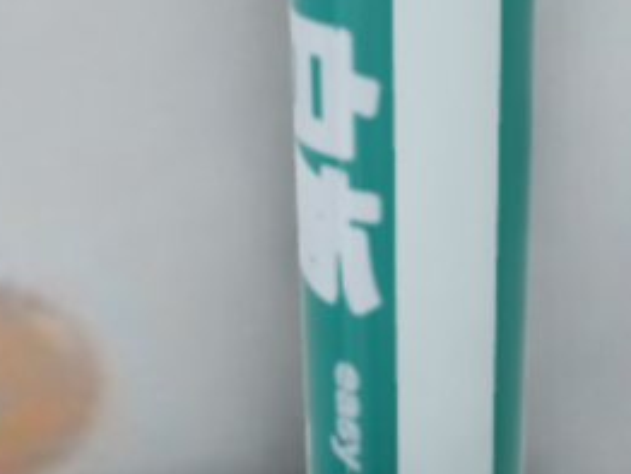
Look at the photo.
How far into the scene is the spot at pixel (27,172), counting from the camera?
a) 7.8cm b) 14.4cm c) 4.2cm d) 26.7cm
b
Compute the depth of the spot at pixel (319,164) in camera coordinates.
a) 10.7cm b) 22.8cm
a
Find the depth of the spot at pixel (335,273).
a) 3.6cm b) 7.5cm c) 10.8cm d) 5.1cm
c
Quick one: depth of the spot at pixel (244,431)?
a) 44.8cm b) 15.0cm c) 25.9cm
b
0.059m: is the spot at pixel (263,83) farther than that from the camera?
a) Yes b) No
a
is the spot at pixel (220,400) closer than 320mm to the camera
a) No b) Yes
b
